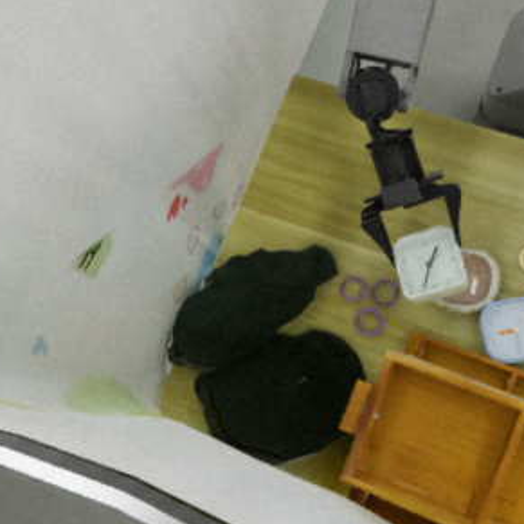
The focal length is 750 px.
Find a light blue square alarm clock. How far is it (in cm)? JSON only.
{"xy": [506, 323], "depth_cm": 103.9}
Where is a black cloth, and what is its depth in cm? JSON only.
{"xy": [249, 298], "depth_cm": 110.8}
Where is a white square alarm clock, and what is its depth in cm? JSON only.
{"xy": [433, 278], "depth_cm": 96.7}
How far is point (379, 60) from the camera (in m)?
0.969
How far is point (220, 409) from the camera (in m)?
1.091
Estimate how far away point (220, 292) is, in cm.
111.4
